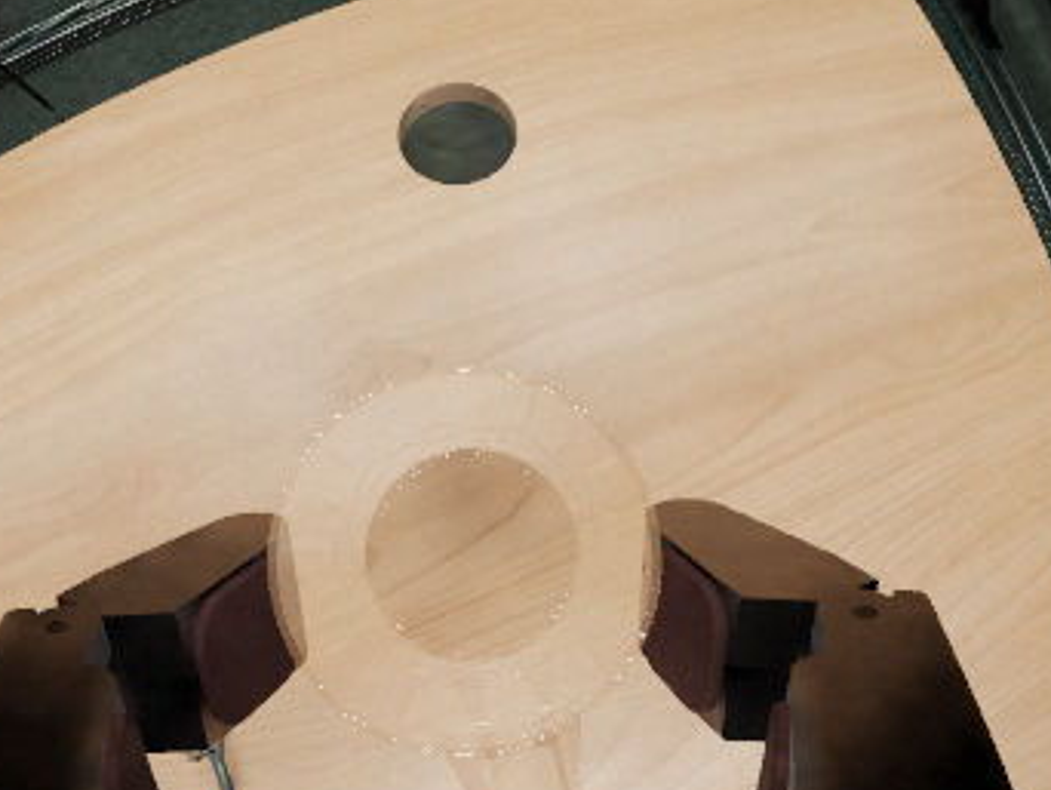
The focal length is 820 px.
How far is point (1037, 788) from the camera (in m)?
0.305
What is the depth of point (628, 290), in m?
0.316
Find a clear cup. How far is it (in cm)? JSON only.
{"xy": [539, 567], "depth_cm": 25.2}
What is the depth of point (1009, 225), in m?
0.319
